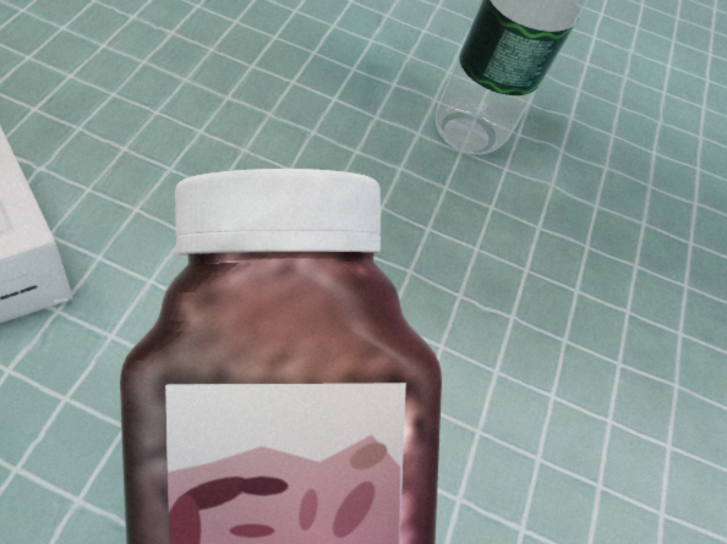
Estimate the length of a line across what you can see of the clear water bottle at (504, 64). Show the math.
Real size ≈ 6.4 cm
Edges: (464, 41), (540, 85)
Size in pixels = √((540 - 464)² + (85 - 41)²) = 88 px
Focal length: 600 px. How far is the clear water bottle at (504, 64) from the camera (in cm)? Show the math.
Depth = focal length × real size / size in pixels = 600 × 6.4 / 88 = 43.6 cm
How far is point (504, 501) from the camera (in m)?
0.353
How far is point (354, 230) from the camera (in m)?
0.107
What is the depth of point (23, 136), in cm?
44.0
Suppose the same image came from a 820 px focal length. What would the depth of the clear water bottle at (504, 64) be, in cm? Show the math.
Depth = focal length × real size / size in pixels = 820 × 6.4 / 88 = 59.6 cm
